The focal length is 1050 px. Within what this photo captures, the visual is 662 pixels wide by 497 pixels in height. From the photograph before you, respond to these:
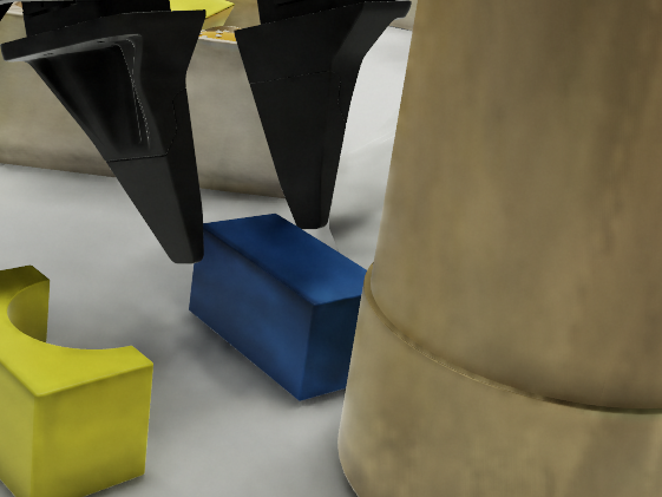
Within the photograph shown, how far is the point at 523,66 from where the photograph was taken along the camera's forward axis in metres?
0.200

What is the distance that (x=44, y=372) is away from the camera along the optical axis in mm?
233

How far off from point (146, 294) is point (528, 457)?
0.526 ft

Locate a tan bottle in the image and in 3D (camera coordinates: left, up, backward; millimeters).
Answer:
[614, 6], at (-51, 44, -189)

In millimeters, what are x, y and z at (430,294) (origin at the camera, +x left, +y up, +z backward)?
(-21, -10, -227)

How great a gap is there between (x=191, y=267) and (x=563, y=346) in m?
0.182

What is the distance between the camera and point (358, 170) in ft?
1.401

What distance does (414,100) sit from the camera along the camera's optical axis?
8.95 inches

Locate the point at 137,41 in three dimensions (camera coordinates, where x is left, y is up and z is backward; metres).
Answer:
(0.050, 0.053, -0.268)

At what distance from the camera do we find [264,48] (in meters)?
0.353

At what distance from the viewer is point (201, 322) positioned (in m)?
0.331

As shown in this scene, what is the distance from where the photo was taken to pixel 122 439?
245mm

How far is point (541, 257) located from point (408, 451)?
0.187 ft

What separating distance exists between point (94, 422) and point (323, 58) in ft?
0.485

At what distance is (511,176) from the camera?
0.207 meters
